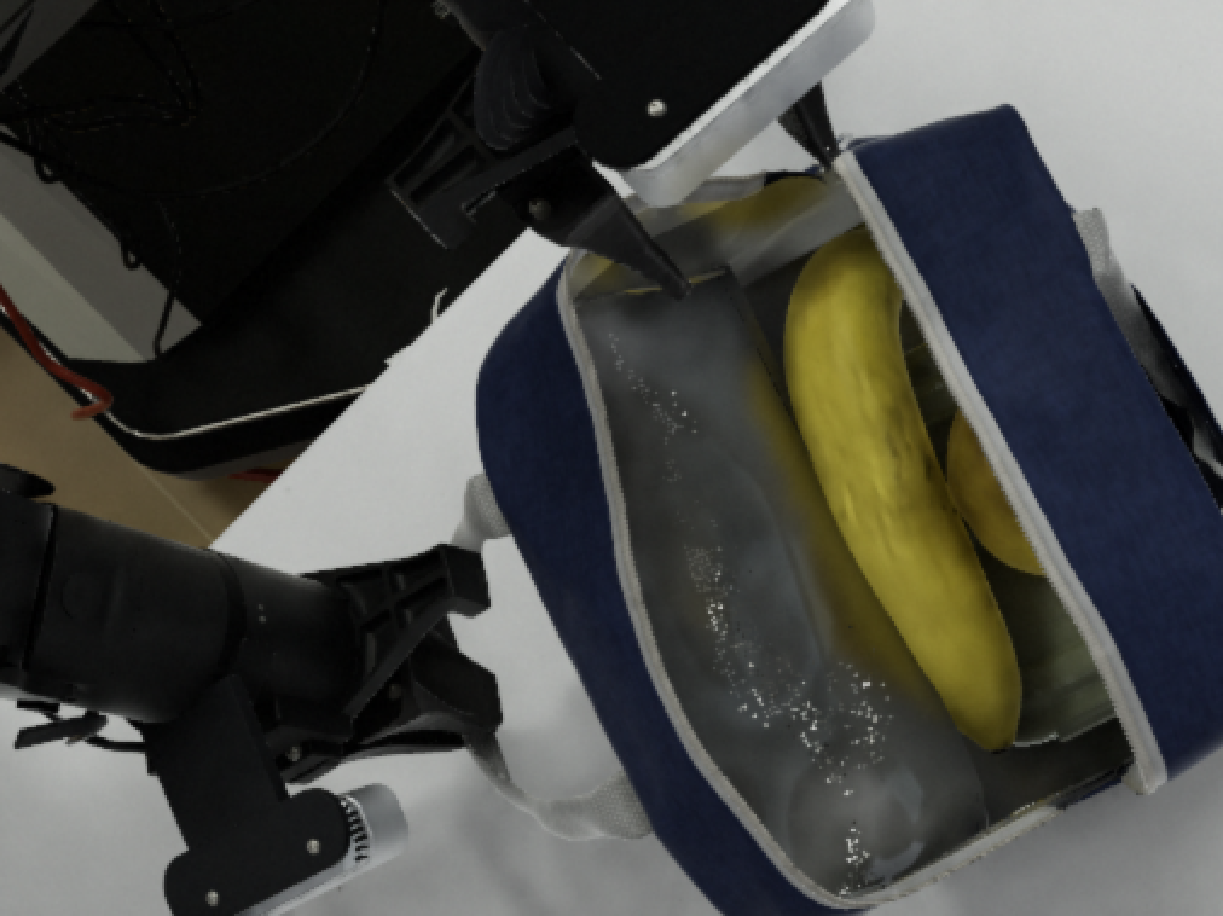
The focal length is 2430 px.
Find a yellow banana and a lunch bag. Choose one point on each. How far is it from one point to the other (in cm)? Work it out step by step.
Yellow banana: pixel (835, 329), depth ≈ 83.6 cm
Lunch bag: pixel (793, 740), depth ≈ 78.7 cm
Offset in the image plane ≈ 13.5 cm
Depth offset = 83.6 − 78.7 = 4.9 cm
Distance = √(offset in the image plane² + depth offset²) = √(13.5² + 4.9²) = 14.4 cm
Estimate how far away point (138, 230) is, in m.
1.467
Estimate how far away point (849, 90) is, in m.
0.948
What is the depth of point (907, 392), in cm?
83.3
